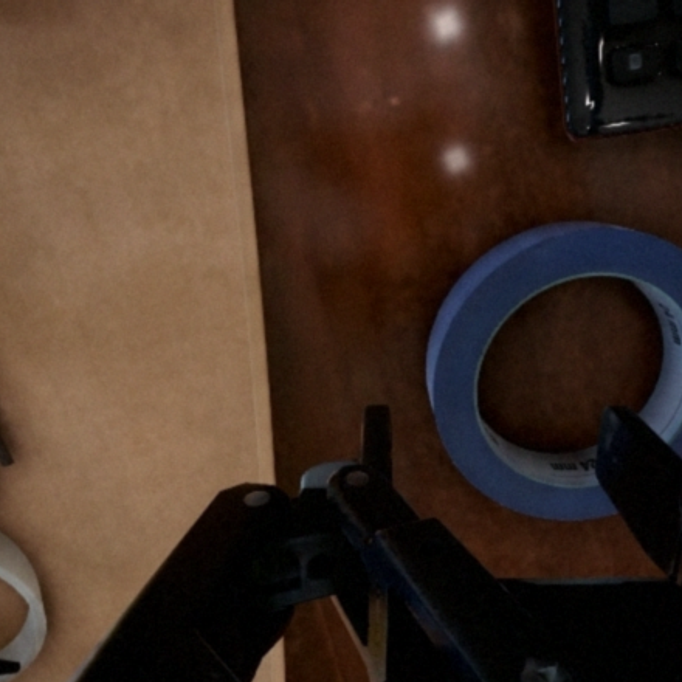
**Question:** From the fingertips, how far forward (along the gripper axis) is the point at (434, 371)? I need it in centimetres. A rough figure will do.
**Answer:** About 5 centimetres.

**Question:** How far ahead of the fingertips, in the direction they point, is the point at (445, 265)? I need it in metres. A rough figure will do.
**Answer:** It's 0.08 metres.

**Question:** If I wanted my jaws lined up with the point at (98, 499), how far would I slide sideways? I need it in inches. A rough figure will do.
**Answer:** My estimate is 6 inches to the left.

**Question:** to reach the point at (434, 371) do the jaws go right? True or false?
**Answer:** False.

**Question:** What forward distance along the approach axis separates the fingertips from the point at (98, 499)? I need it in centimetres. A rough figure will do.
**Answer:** Roughly 7 centimetres.

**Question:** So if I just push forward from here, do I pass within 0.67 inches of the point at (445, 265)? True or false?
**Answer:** False.

